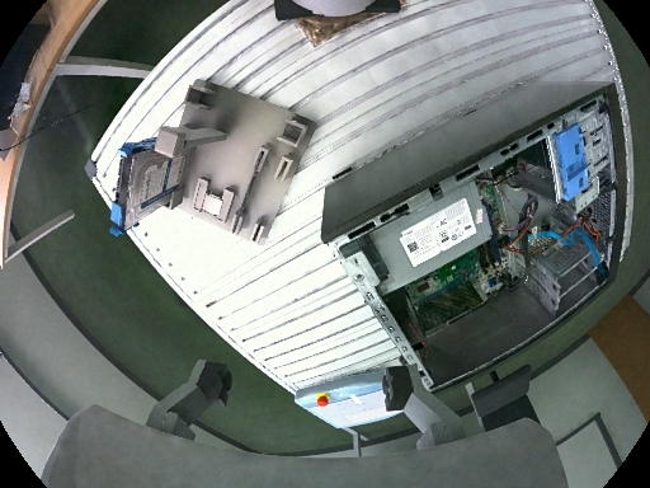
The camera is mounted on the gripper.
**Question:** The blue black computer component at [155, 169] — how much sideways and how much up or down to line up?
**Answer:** Jog 8.1 inches left and 3.0 inches up.

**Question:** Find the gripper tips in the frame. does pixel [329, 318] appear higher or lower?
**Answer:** In the frame, pixel [329, 318] appears higher than the gripper tips.

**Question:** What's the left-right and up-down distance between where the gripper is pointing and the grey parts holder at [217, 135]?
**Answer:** That's 5.4 inches left and 4.2 inches up.

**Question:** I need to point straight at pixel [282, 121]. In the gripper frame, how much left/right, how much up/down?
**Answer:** Move the gripper 2.0 inches left and 4.6 inches up.

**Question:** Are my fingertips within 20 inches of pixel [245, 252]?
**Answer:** Yep.

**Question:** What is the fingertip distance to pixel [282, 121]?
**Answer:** Approximately 12.8 inches.

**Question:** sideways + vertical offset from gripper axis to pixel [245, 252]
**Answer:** To center pixel [245, 252] on the tool axis, the gripper moves 5.1 inches left and 3.8 inches down.

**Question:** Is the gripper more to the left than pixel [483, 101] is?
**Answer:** Yep.

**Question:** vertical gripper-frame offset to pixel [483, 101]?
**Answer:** Just 6.9 inches up.

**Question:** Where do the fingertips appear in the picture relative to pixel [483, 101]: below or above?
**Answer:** The fingertips appear below pixel [483, 101] in the picture.

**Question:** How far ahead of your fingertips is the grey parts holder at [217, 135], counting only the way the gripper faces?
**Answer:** 10.4 inches more.

